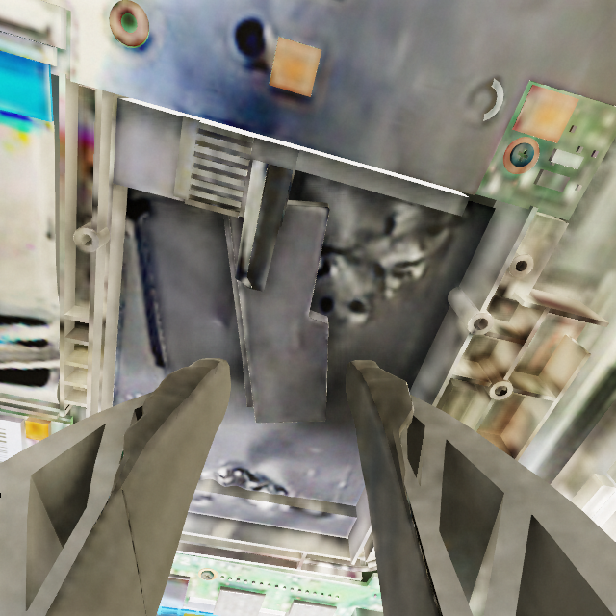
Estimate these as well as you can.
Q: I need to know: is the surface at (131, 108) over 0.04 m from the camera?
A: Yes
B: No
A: A
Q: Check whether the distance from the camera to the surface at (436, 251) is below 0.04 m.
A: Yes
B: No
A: B
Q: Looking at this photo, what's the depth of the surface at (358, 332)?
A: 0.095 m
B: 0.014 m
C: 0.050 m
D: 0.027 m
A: A
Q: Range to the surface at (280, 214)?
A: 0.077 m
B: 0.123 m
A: A
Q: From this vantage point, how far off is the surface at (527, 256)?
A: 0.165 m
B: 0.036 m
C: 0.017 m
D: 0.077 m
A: D
